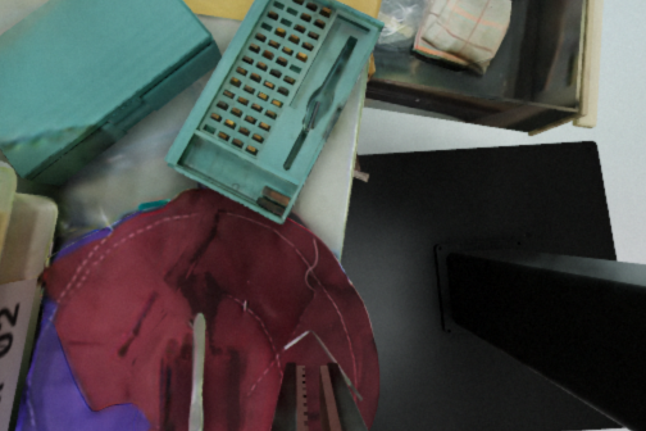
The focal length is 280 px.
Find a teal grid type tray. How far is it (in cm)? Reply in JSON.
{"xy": [295, 148], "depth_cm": 15.3}
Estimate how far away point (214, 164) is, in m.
0.149
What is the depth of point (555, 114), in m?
0.371
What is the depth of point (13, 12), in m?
0.170
